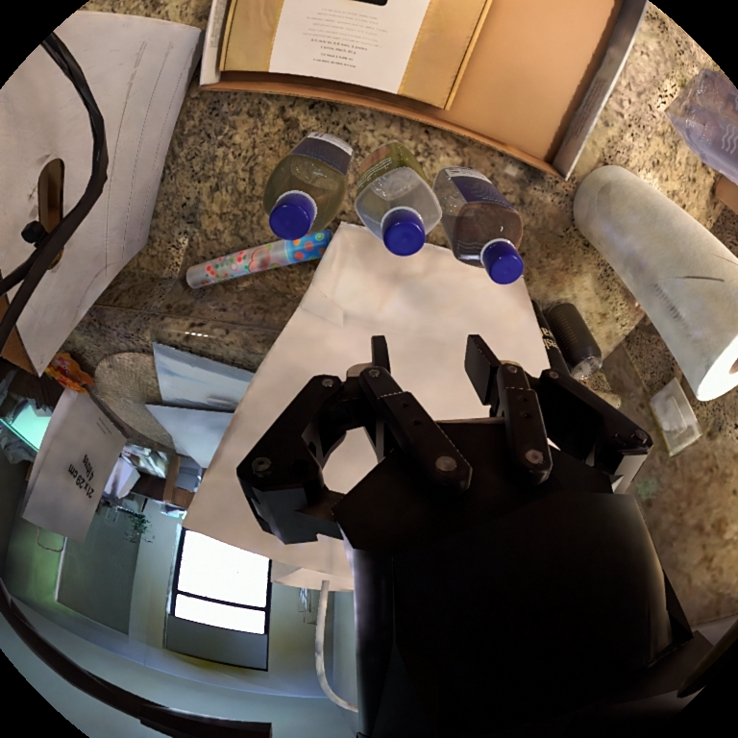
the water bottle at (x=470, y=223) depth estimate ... 23.2 centimetres
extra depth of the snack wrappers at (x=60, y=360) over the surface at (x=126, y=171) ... 15.4 centimetres
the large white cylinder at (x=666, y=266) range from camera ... 18.8 centimetres
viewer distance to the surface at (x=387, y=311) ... 30.8 centimetres
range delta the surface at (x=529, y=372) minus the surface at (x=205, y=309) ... -15.1 centimetres
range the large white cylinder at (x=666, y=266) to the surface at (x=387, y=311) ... 28.0 centimetres
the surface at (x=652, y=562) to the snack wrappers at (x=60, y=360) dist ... 67.9 centimetres
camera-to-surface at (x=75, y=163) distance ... 13.1 centimetres
